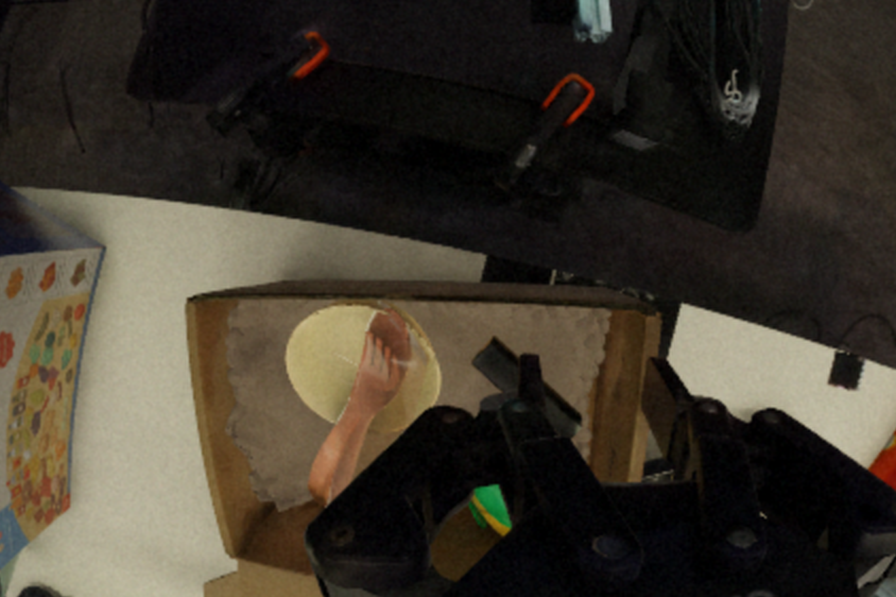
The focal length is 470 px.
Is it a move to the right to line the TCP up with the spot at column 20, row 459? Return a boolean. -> false
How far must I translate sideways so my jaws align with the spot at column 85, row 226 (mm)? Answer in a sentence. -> The side offset from the fingertips to the spot at column 85, row 226 works out to 382 millimetres to the left.
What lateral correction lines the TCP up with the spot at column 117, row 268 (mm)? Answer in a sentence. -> Laterally, the spot at column 117, row 268 lies away from the gripper tips by 345 millimetres to the left.
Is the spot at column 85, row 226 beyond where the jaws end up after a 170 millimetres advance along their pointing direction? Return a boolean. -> false
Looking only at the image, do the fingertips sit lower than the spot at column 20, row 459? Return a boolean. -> False.
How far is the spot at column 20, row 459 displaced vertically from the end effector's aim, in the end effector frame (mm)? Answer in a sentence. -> The gripper's vertical error to the spot at column 20, row 459, expressed in its own frame, is 92 millimetres down.
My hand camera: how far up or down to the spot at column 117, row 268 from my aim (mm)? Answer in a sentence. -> Aligning the fingers with the spot at column 117, row 268, as seen in the wrist camera, takes a vertical move of 26 millimetres up.
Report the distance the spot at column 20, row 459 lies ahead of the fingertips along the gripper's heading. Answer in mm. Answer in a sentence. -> The approach depth from the fingertips to the spot at column 20, row 459 is about 12 millimetres.
